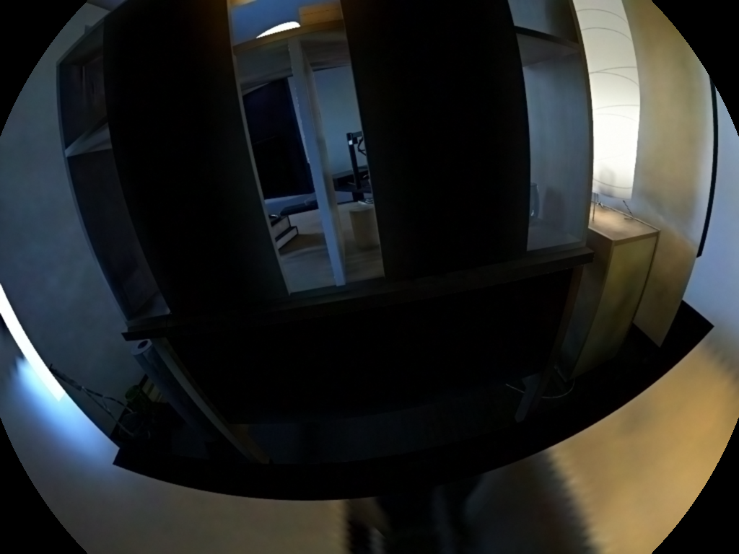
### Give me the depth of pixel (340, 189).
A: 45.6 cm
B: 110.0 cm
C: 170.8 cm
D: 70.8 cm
C

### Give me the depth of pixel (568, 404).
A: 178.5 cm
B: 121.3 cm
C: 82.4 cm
C

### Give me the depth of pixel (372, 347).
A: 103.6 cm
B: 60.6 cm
B

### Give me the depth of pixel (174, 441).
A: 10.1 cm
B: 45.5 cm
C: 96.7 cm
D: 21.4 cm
C

